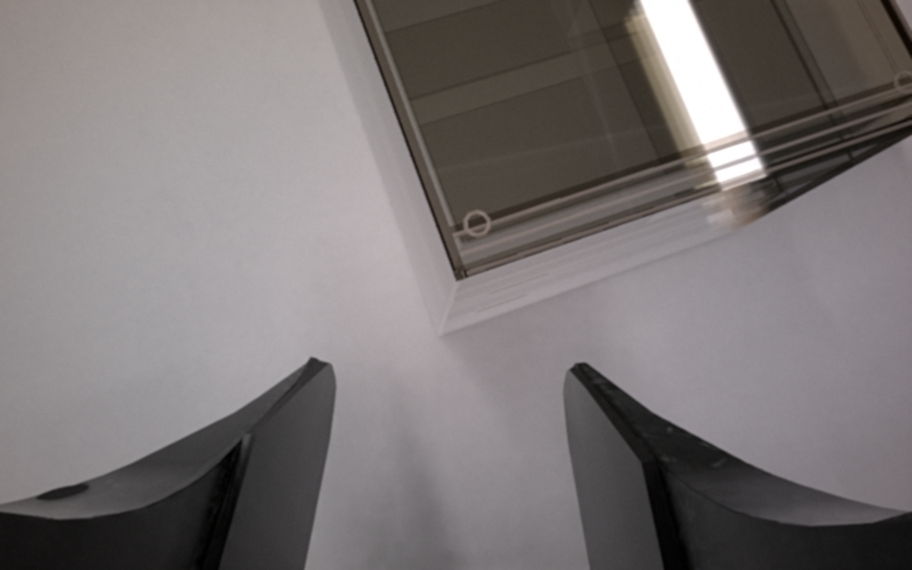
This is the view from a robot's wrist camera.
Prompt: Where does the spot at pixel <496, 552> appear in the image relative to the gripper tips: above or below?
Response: In the image, the spot at pixel <496, 552> is below the gripper tips.

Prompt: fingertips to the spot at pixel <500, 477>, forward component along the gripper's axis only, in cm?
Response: The remaining forward travel before the fingers are even with the spot at pixel <500, 477> is 1.3 centimeters.

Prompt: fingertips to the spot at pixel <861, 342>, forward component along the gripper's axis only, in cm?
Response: The remaining forward travel before the fingers are even with the spot at pixel <861, 342> is 6.4 centimeters.

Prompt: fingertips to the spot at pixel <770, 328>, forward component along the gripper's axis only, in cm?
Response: The remaining forward travel before the fingers are even with the spot at pixel <770, 328> is 6.7 centimeters.

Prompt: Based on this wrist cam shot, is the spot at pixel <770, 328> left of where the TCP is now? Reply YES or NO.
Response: NO

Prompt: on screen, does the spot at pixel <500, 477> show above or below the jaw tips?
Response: In the image, the spot at pixel <500, 477> is below the jaw tips.

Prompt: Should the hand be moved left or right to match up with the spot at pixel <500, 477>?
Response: With respect to the fingers, the spot at pixel <500, 477> is located on the right.

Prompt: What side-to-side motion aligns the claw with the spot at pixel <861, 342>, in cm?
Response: The TCP must translate sideways to align with the spot at pixel <861, 342>, by 16.9 centimeters to the right.

